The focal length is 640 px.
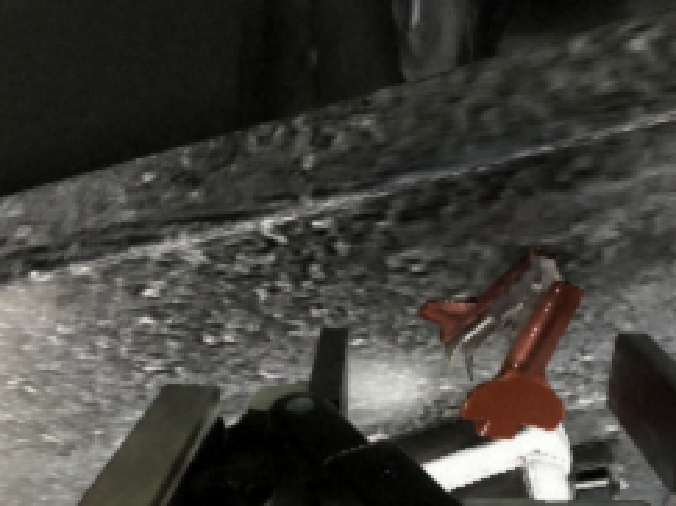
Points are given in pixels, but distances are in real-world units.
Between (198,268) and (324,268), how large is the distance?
0.04 m

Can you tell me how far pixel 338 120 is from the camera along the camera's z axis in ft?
0.59

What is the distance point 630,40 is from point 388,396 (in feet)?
0.58

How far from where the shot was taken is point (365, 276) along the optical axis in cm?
19.7

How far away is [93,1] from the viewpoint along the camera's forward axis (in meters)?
0.28

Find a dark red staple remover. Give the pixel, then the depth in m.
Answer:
(535,309), 0.181 m

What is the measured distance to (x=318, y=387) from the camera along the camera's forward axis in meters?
0.13

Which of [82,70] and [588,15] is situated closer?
[82,70]

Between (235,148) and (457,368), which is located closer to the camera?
(235,148)

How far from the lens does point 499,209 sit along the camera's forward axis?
173 mm

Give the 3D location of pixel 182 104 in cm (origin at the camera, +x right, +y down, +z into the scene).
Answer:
(-5.3, -5.1, 22.9)

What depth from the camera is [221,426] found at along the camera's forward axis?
11.2 centimetres

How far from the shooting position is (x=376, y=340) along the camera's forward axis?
0.23m

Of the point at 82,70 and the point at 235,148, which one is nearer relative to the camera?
the point at 235,148

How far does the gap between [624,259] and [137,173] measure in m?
0.15

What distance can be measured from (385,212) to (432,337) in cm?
8.1

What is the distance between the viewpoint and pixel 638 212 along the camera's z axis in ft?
0.58

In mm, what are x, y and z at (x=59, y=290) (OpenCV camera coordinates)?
(-81, 11, 193)
